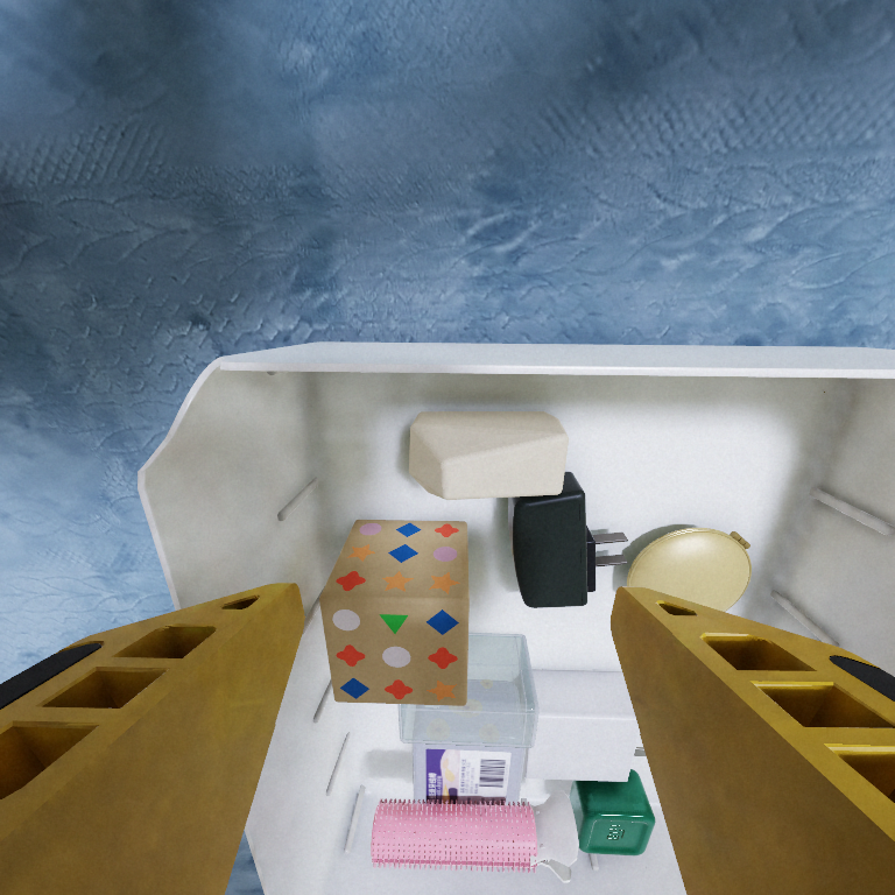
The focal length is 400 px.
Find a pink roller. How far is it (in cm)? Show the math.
Position in the image: (466, 832)
Edge pixels: (373, 821), (577, 837)
Size in pixels = sqrt((577 - 373)^2 + (837 - 821)^2) = 205 px
Real size: about 10.5 cm
Distance = focal length * real size / size in pixels = 400 * 10.5 / 205 = 20.5 cm
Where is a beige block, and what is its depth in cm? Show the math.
Position in the image: (435, 460)
Edge pixels: (409, 455), (566, 455)
Size in pixels = 566 - 409 = 157 px
Real size: about 5.9 cm
Distance = focal length * real size / size in pixels = 400 * 5.9 / 157 = 15.0 cm
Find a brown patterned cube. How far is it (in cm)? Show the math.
Position in the image: (403, 631)
Edge pixels: (320, 610), (469, 613)
Size in pixels = sqrt((469 - 320)^2 + (613 - 610)^2) = 149 px
Real size: about 5.5 cm
Distance = focal length * real size / size in pixels = 400 * 5.5 / 149 = 14.8 cm
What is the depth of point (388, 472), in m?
0.188
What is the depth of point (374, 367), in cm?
8.2
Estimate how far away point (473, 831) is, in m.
0.205
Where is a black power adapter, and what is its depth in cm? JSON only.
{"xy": [555, 564], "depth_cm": 17.6}
